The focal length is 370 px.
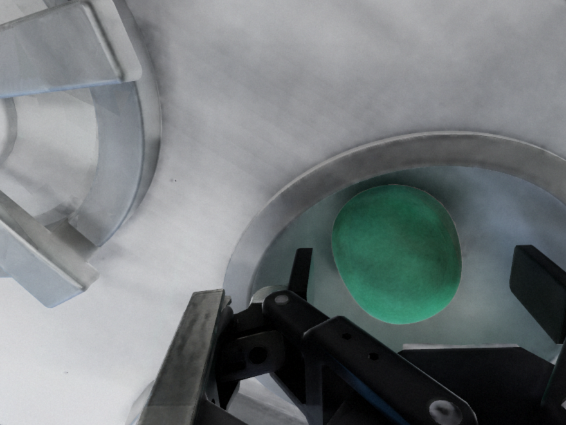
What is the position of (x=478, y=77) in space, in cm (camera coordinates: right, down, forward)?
(5.8, -4.0, 10.1)

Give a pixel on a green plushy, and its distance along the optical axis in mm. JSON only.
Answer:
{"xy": [392, 247], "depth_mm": 146}

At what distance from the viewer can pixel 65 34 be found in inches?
3.27

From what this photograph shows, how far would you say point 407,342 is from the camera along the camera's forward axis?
0.690ft

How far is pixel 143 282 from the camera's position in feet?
0.512

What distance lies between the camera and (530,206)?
0.148 m

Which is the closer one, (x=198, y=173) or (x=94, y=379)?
(x=198, y=173)

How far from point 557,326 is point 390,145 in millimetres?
85

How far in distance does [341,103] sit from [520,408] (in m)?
0.089

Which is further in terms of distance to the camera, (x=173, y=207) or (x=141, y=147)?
(x=173, y=207)

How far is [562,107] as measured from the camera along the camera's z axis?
102mm

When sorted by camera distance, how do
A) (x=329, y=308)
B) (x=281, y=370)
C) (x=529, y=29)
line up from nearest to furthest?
(x=529, y=29) → (x=281, y=370) → (x=329, y=308)

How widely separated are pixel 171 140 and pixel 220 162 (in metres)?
0.016

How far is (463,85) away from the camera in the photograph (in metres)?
0.102

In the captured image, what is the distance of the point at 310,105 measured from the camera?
11.1cm

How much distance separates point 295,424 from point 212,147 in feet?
0.500

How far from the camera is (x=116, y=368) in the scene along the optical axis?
187 millimetres

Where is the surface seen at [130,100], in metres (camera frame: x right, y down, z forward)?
(-0.040, -0.030, 0.104)
